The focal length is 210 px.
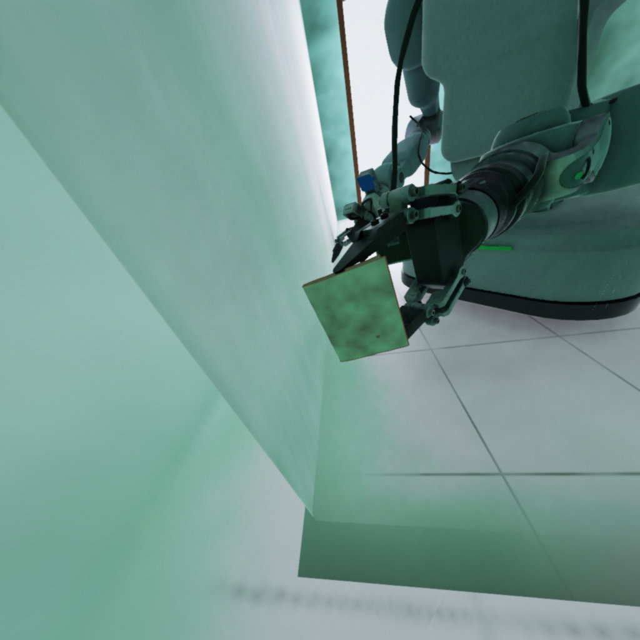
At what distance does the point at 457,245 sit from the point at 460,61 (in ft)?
1.69

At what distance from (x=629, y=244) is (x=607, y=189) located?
0.961ft

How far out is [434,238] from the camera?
0.522 feet

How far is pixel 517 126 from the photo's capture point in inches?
8.74

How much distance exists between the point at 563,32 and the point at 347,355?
599 mm

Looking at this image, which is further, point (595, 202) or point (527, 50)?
point (595, 202)

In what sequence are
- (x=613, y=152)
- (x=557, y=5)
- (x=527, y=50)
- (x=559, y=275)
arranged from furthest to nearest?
(x=559, y=275), (x=527, y=50), (x=557, y=5), (x=613, y=152)

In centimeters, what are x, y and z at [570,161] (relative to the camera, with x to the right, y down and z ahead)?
(21.5, -13.6, 17.9)

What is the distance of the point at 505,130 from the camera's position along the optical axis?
0.762 ft

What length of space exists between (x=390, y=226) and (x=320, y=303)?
0.213ft

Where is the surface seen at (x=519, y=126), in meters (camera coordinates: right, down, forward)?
(0.210, -0.204, 0.221)

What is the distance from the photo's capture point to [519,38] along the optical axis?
1.131 ft

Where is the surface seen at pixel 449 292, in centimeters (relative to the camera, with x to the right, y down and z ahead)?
(10.8, -2.3, 17.4)

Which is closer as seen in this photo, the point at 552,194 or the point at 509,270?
the point at 552,194

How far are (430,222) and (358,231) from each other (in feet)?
0.20

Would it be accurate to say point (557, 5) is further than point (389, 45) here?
No

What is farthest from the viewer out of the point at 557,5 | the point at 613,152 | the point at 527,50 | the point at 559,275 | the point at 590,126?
the point at 559,275

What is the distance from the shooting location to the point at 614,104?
21.5 centimetres

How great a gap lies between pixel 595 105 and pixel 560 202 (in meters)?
0.48

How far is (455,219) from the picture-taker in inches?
6.62

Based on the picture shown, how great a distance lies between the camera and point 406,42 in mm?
193

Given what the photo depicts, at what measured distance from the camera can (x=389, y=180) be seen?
0.60m

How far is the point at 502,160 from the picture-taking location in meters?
0.20
